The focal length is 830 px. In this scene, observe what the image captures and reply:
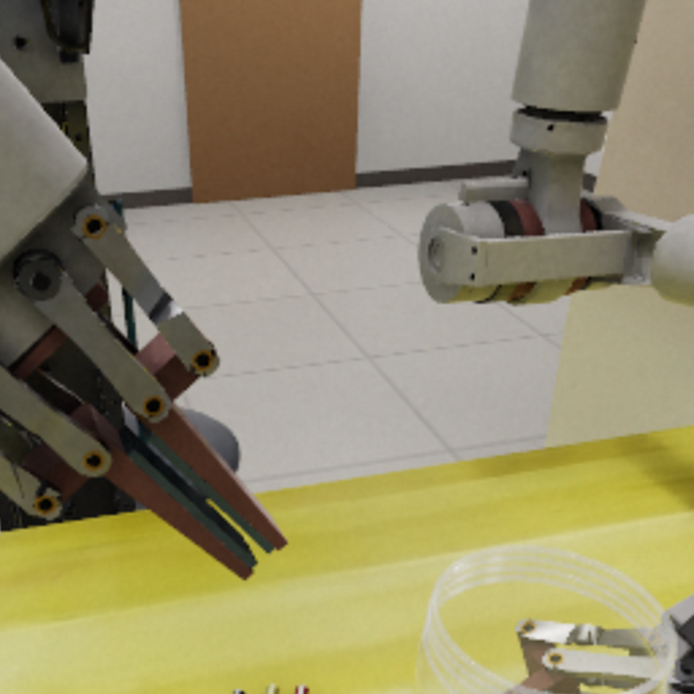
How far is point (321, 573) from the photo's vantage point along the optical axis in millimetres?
523

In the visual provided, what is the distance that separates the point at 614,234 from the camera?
0.579 metres

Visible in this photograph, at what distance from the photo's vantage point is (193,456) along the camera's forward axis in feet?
0.780

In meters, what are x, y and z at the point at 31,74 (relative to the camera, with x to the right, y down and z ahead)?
(-0.238, -0.196, 0.633)

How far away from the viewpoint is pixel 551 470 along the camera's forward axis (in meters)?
0.651

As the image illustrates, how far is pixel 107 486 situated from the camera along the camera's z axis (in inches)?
33.52

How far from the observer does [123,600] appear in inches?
19.25

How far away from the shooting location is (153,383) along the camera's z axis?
221 millimetres

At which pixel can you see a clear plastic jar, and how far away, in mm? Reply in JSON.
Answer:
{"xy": [584, 689], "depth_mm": 278}

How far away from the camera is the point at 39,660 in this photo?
1.437 ft
